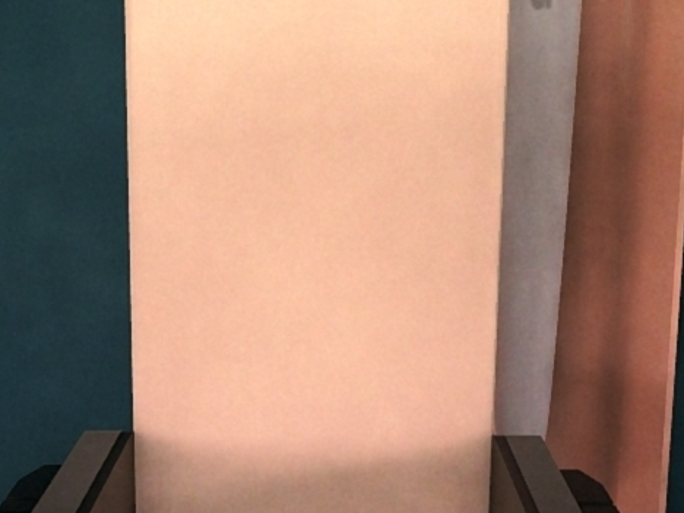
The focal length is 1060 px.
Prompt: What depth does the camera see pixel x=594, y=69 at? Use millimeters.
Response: about 191 mm

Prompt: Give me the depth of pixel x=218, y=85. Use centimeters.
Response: about 13.8 cm

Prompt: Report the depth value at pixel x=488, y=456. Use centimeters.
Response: about 14.9 cm

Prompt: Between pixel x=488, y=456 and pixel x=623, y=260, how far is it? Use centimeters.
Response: about 6.4 cm

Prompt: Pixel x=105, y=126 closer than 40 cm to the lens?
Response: yes

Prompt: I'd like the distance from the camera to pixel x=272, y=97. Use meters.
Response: about 0.138 m

